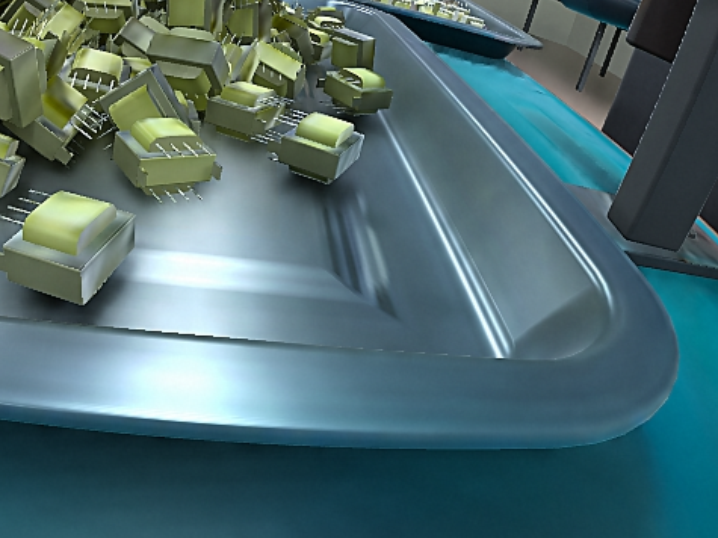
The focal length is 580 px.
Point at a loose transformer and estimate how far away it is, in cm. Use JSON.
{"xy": [362, 97], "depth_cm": 16.9}
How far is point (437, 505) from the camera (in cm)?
7.4
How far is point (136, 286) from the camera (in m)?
0.093
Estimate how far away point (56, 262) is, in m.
0.074
